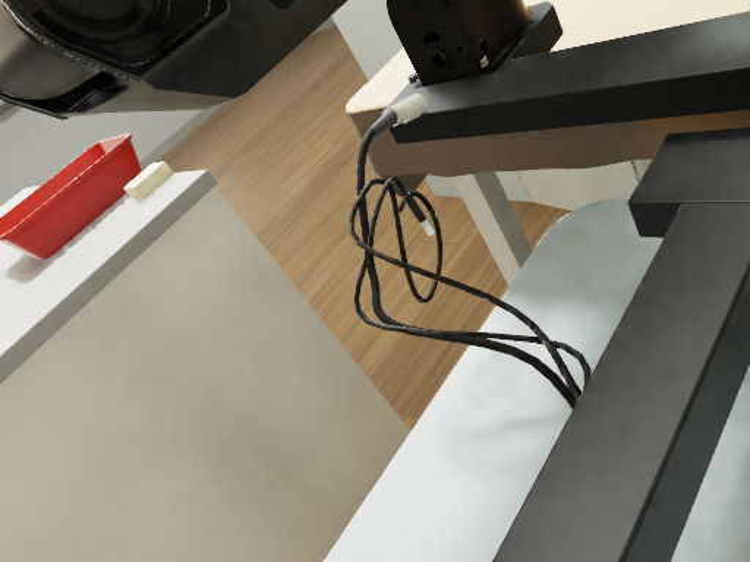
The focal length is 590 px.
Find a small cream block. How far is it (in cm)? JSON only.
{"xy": [156, 176], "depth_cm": 89.7}
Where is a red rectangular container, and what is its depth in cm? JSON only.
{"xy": [85, 188], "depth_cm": 93.3}
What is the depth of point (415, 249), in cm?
184.0
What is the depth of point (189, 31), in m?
0.24
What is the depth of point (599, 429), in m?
0.22
